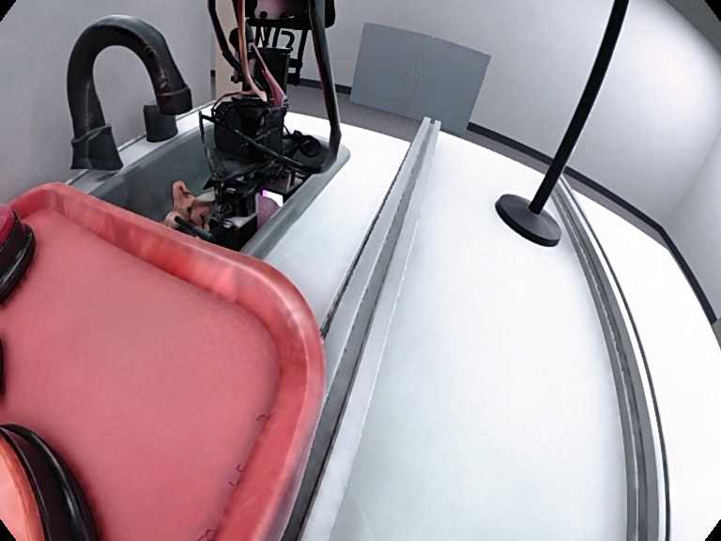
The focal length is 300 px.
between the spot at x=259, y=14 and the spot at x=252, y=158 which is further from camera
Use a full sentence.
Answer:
Of the spot at x=259, y=14 and the spot at x=252, y=158, the one farther from the camera is the spot at x=252, y=158.
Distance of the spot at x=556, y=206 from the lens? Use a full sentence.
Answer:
The camera depth at the spot at x=556, y=206 is 34.5 cm.
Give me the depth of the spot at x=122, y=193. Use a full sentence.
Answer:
The spot at x=122, y=193 sits 19.8 cm from the camera.
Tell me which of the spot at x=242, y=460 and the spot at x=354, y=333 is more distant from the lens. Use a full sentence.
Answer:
Comparing the spot at x=242, y=460 with the spot at x=354, y=333, the object at greater depth is the spot at x=354, y=333.
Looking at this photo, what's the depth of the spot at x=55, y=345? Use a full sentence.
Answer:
From where the picture was taken, the spot at x=55, y=345 is about 9.0 cm away.
